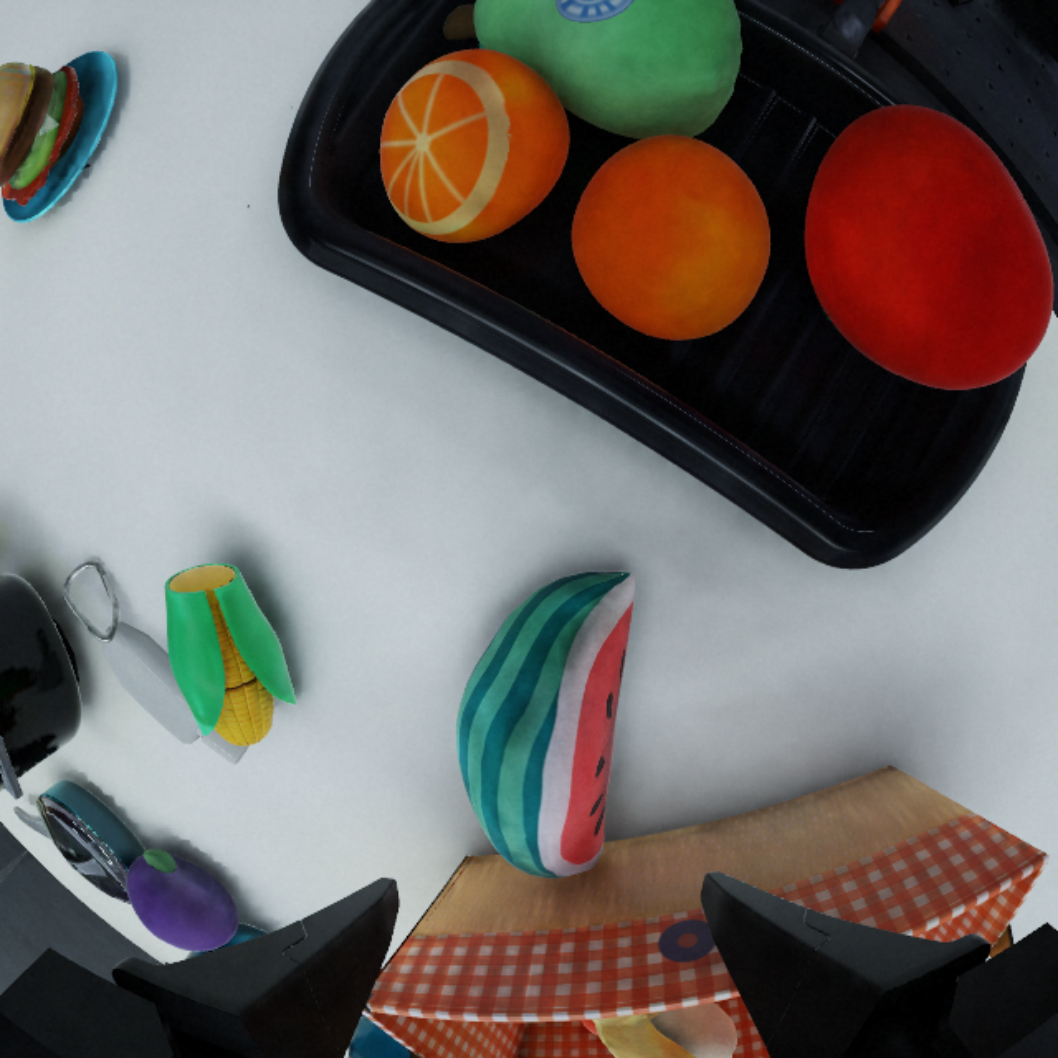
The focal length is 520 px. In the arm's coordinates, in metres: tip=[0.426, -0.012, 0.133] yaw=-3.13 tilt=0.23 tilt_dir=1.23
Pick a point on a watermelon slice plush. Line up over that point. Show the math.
Watermelon slice plush: pixel (551, 662)
Spot straight below the gripper: (557, 810)
Gap right in the picture ≈ -0.003 m
Gap up in the picture ≈ 0.049 m
Picture right, in the arm's axes = (cos(yaw), sin(yaw)) = (cos(-3.13), sin(-3.13)) = (-1.000, -0.012)
Picture up, in the arm's axes = (-sin(yaw), cos(yaw)) = (0.012, -1.000)
Move = gap right × picture right + gap up × picture up = -0.003 × (-1.000, -0.012) + 0.049 × (0.012, -1.000) = (0.004, -0.049) m
New position = tip + move = (0.426, -0.012) + (0.004, -0.049) = (0.430, -0.061) m
Length of the move = √(0.004² + (-0.049)²) = 0.049 m
Lined up before the move (within 0.02 m)? 0.049 ≥ 0.02, so no
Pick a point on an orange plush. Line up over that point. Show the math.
Orange plush: pixel (673, 280)
Spot straight below the gripper: (557, 810)
Gap right in the picture ≈ 0.025 m
Gap up in the picture ≈ 0.153 m
Picture right, in the arm's axes = (cos(yaw), sin(yaw)) = (cos(-3.13), sin(-3.13)) = (-1.000, -0.012)
Picture up, in the arm's axes = (-sin(yaw), cos(yaw)) = (0.012, -1.000)
Move = gap right × picture right + gap up × picture up = 0.025 × (-1.000, -0.012) + 0.153 × (0.012, -1.000) = (-0.023, -0.153) m
New position = tip + move = (0.426, -0.012) + (-0.023, -0.153) = (0.403, -0.165) m
Length of the move = √((-0.023)² + (-0.153)²) = 0.155 m
Lined up before the move (within 0.02 m)? 0.155 ≥ 0.02, so no
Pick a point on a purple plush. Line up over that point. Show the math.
Purple plush: pixel (205, 921)
Spot straight below the gripper: (557, 810)
Gap right in the picture ≈ -0.214 m
Gap up in the picture ≈ -0.175 m
Picture right, in the arm's axes = (cos(yaw), sin(yaw)) = (cos(-3.13), sin(-3.13)) = (-1.000, -0.012)
Picture up, in the arm's axes = (-sin(yaw), cos(yaw)) = (0.012, -1.000)
Move = gap right × picture right + gap up × picture up = -0.214 × (-1.000, -0.012) + (-0.175) × (0.012, -1.000) = (0.212, 0.178) m
New position = tip + move = (0.426, -0.012) + (0.212, 0.178) = (0.638, 0.166) m
Length of the move = √(0.212² + 0.178²) = 0.277 m
Lined up before the move (within 0.02 m)? 0.277 ≥ 0.02, so no
